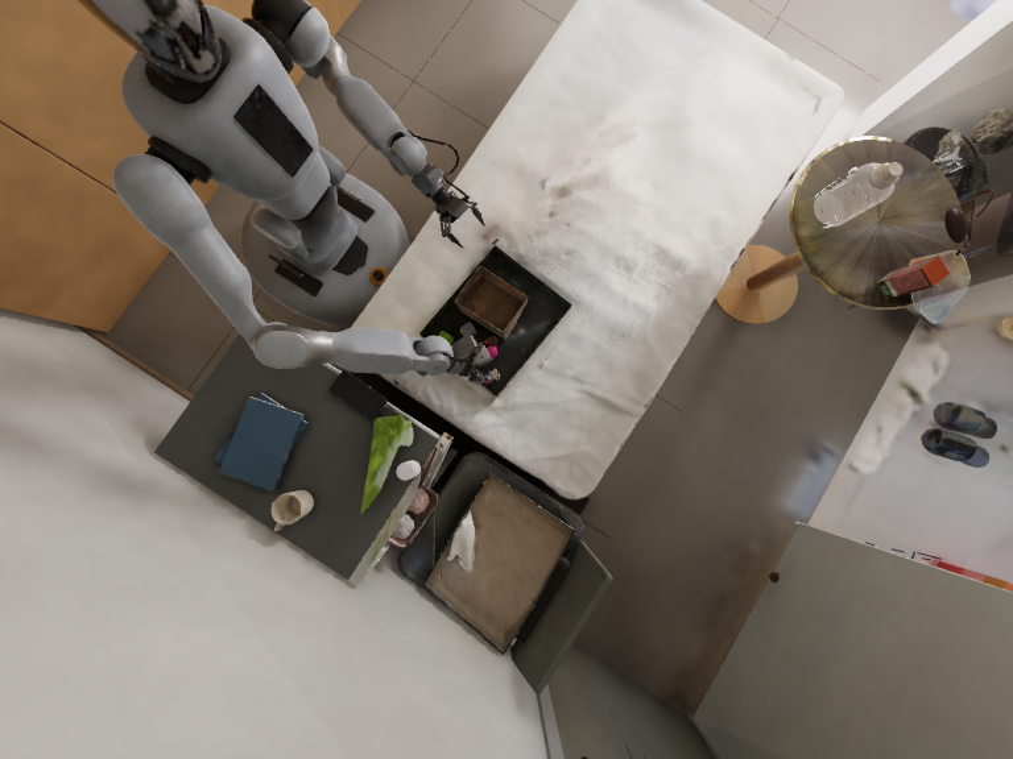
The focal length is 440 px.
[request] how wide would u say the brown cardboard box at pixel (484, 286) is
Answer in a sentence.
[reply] The brown cardboard box at pixel (484, 286) is roughly 0.7 feet across.
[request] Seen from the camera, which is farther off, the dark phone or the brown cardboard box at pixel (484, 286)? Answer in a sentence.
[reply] Between the dark phone and the brown cardboard box at pixel (484, 286), the greater distance from the camera belongs to the brown cardboard box.
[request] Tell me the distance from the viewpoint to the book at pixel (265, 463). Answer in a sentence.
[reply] From the viewpoint of this photo, the book at pixel (265, 463) is 3.9 feet away.
